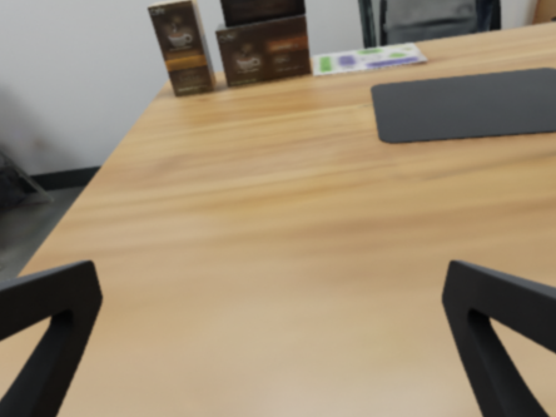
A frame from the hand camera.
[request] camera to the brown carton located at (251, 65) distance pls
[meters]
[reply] 0.684 meters.
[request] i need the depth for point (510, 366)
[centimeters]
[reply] 8.5 centimeters.
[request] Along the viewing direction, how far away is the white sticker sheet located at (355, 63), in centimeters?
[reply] 69.6 centimeters.
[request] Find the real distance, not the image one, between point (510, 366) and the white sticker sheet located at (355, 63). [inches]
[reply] 27.1 inches.
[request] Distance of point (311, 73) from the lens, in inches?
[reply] 27.4 inches.
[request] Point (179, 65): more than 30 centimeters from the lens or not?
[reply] Yes.
